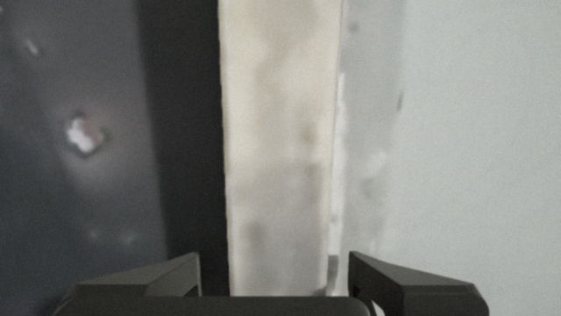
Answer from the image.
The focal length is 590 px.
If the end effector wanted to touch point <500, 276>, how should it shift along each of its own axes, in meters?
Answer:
right by 0.087, down by 0.010 and forward by 0.012
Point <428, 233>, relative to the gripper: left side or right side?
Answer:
right
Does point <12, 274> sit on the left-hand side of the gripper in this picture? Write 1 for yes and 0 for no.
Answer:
1
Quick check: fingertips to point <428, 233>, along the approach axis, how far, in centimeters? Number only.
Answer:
0.9
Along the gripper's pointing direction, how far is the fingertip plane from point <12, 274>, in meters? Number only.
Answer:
0.017
